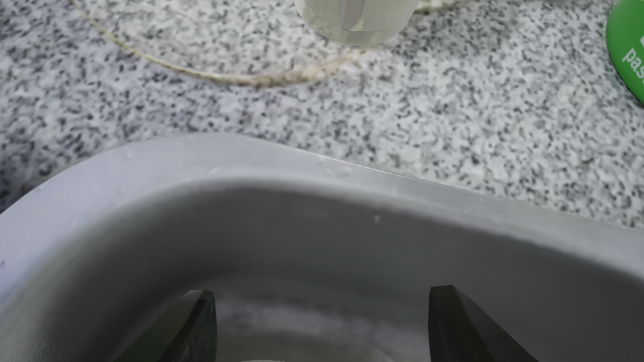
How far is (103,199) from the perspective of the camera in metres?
0.218

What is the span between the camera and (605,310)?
28.1cm

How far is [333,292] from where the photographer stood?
34.4cm

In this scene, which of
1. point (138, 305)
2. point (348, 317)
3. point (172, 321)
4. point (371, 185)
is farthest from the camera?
point (348, 317)

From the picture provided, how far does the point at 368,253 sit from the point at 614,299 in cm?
13.0

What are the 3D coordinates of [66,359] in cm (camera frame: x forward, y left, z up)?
(25.2, 12.4, -8.7)

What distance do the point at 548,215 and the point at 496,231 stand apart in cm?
2.9

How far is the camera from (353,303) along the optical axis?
34.9 cm

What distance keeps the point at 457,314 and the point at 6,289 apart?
0.182 m

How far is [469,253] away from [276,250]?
10.7cm

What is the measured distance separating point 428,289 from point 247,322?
0.410ft

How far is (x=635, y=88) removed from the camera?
0.949ft

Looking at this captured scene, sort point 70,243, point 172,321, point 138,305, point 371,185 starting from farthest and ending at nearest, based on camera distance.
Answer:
point 138,305 > point 371,185 > point 70,243 > point 172,321

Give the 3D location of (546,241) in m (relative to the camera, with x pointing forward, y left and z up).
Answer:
(0.245, -0.107, -0.029)

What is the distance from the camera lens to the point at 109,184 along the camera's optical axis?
22.1 cm

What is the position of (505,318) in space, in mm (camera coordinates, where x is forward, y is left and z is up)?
(330, -118, -88)

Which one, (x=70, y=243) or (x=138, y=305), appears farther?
(x=138, y=305)

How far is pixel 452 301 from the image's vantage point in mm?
91

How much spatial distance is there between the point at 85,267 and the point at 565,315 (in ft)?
0.852

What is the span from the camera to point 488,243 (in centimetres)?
25.3

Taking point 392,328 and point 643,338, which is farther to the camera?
point 392,328

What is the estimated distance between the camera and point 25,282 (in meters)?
0.200

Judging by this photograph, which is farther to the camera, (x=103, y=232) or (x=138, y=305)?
(x=138, y=305)
